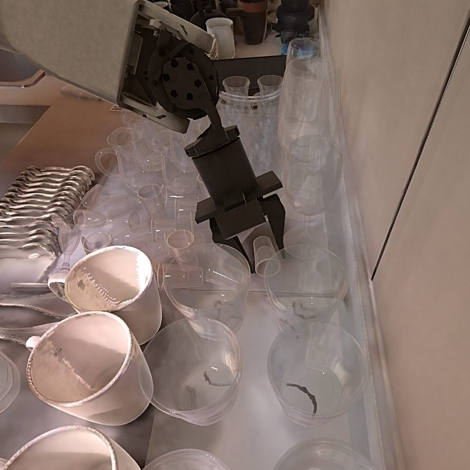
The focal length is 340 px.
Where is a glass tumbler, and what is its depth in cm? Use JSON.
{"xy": [309, 395], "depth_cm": 34.3}
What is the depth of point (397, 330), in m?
0.307
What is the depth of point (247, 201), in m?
0.364
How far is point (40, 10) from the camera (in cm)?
29.2
